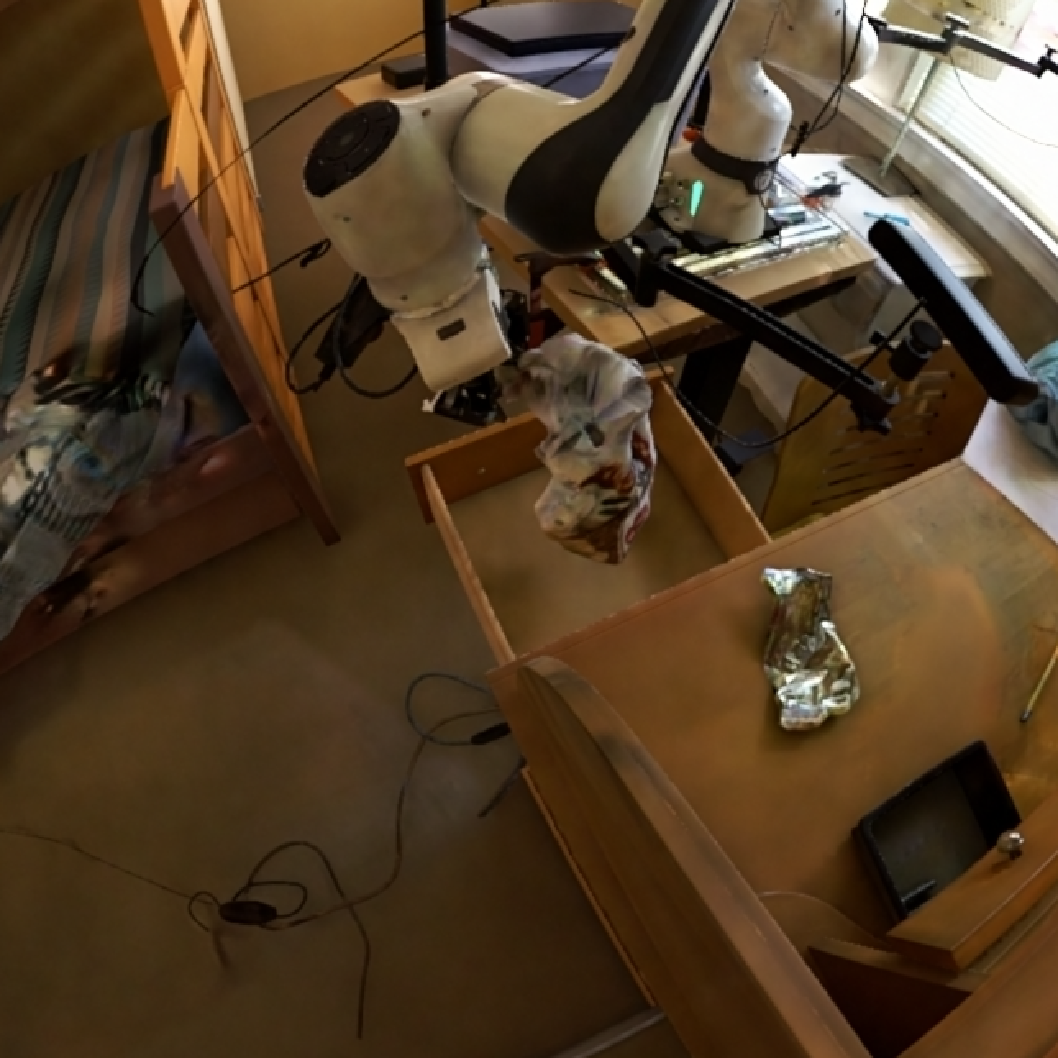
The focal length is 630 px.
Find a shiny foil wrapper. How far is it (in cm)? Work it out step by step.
Location: (804, 661)
Edge pixels: (786, 570), (822, 721)
Apparent span = sqrt((822 - 786)**2 + (721 - 570)**2) = 155 px
Actual span ~ 15.3 cm
Depth = focal length * actual span / apparent span = 630 * 15.3 / 155 = 62.2 cm
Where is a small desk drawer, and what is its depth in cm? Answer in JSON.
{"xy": [932, 930], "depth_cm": 34.3}
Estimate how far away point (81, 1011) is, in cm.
90.3
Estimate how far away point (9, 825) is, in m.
1.022
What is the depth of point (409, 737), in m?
1.284
